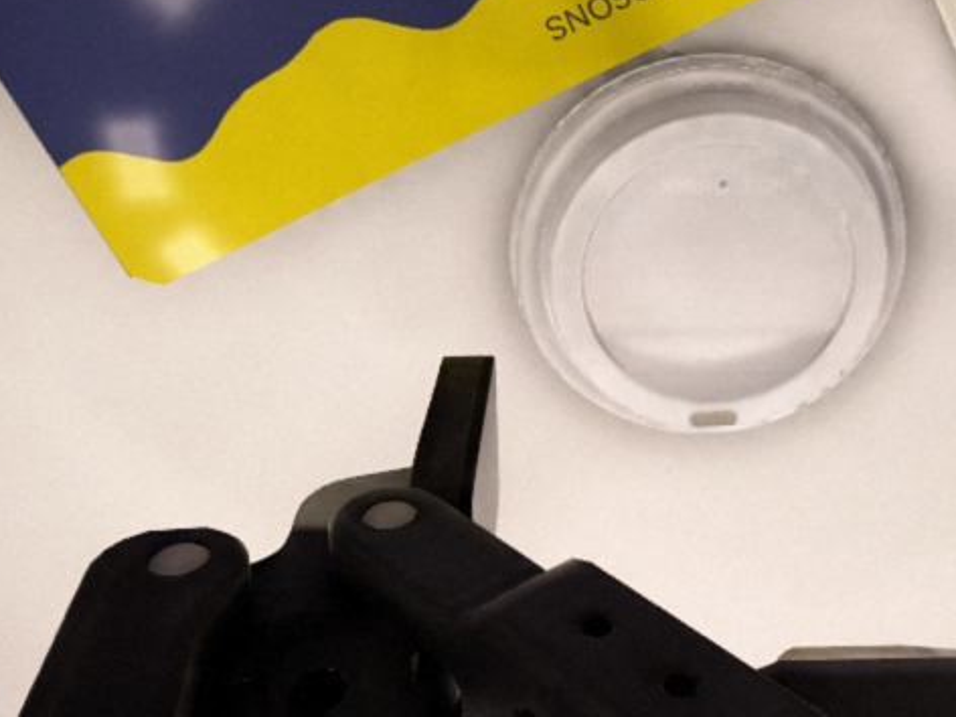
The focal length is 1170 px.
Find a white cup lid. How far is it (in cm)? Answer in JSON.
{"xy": [639, 223], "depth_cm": 25.3}
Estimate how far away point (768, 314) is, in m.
0.262
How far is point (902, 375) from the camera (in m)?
0.287
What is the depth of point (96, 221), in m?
0.220
